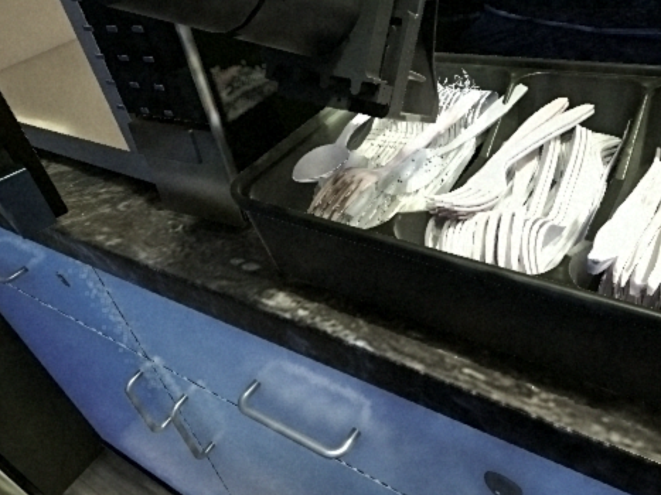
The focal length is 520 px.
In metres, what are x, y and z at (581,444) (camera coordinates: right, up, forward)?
(0.119, -0.094, 0.249)

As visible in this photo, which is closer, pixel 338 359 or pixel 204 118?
pixel 338 359

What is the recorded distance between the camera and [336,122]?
40.3 centimetres

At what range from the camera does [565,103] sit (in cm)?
39.2

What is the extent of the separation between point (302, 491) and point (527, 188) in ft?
1.396

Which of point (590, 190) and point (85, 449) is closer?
point (590, 190)

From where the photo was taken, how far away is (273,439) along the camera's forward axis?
0.530m

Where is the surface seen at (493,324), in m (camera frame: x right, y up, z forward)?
(0.085, -0.040, 0.272)

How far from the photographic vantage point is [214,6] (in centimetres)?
19.1

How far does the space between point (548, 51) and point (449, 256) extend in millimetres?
452

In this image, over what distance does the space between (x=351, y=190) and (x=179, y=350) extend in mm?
294

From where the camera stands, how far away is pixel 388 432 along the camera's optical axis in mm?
378

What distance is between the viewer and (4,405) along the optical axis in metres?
0.989

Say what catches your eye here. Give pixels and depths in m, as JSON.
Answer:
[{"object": "white fork", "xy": [364, 176], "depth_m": 0.324}, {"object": "white forks", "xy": [486, 190], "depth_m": 0.323}, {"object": "counter door", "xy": [104, 378], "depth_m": 0.794}]

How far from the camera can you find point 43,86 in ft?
2.139

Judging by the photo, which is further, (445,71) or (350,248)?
(445,71)

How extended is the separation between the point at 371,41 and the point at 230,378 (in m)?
0.354

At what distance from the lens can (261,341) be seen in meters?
0.404
